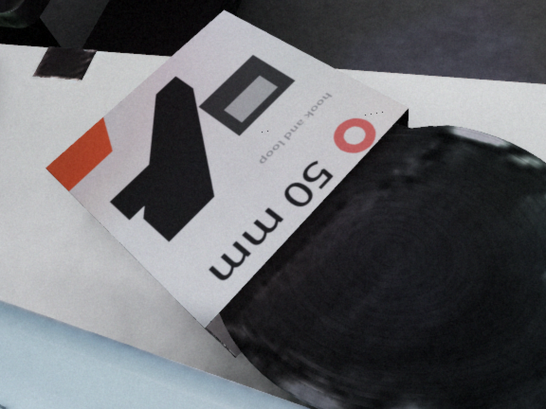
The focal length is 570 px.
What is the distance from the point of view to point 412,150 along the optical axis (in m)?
0.319

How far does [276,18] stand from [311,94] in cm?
131.4

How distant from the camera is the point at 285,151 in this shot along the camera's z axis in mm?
329

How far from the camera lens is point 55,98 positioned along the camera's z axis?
1.555 ft

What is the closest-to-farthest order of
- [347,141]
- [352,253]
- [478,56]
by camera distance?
[352,253]
[347,141]
[478,56]

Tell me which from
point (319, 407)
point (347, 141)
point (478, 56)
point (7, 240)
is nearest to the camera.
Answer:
point (319, 407)

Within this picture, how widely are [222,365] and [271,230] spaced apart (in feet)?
0.297

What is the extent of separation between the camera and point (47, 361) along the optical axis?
134 millimetres

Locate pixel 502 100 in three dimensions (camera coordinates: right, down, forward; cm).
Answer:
(15.7, -7.1, 38.6)

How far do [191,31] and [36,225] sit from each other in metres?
1.054

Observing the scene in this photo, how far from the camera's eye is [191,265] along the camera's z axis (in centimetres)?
30.8

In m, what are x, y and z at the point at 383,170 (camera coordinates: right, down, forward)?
(0.061, -0.019, 0.316)

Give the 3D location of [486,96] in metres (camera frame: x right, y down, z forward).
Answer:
(0.148, -0.075, 0.391)

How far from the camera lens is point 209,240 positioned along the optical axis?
312mm

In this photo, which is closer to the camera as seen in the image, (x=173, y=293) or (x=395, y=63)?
(x=173, y=293)

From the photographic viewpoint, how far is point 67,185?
0.354 metres

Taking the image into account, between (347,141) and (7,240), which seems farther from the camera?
(7,240)

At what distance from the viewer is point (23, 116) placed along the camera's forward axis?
0.471m

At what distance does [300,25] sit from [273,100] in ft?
4.183

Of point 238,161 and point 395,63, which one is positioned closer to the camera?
point 238,161

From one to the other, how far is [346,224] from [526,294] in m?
0.094

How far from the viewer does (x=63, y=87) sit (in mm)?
479

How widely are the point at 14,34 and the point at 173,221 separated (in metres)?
0.798
